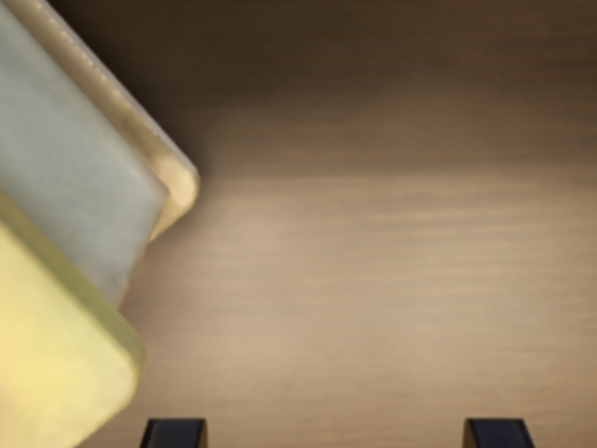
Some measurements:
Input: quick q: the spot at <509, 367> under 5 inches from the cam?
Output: Nope.
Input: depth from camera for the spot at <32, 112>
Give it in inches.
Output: 8.5 inches.
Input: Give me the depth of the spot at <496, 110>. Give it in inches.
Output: 10.4 inches.
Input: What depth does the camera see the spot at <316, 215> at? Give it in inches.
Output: 10.7 inches.
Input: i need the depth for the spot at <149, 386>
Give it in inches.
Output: 11.2 inches.
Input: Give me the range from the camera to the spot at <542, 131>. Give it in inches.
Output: 10.4 inches.
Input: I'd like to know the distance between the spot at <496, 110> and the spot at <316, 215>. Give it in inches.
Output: 2.0 inches.
